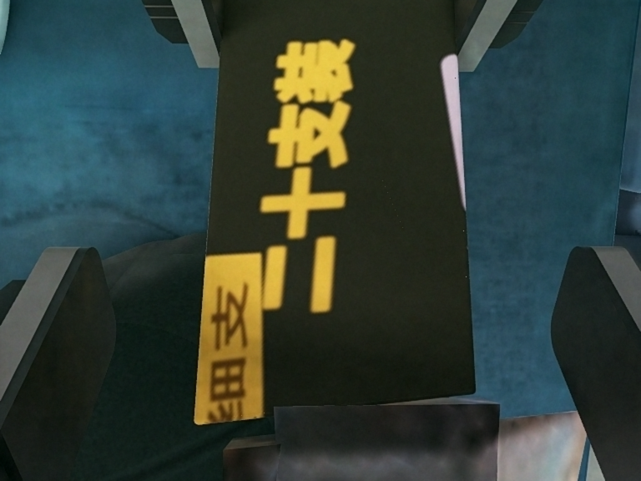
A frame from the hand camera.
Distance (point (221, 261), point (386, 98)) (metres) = 0.04
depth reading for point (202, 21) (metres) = 0.12
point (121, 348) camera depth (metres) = 0.24
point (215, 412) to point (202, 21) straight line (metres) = 0.07
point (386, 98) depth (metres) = 0.12
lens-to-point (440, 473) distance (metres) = 0.11
